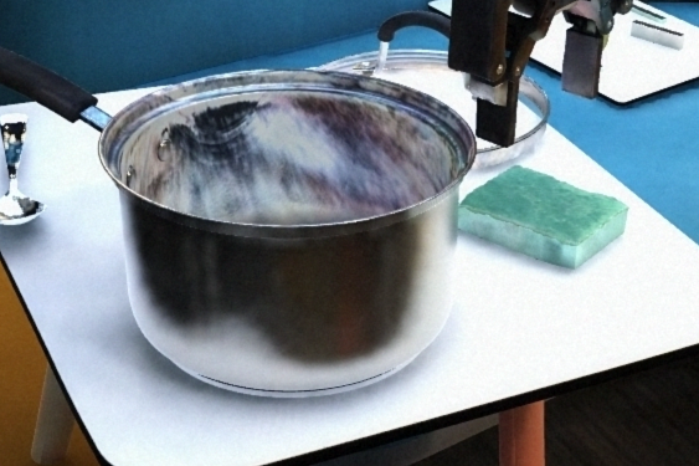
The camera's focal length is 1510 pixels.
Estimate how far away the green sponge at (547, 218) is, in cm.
86.6
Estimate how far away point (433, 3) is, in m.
1.62
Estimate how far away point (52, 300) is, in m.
0.77
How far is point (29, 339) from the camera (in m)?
1.86
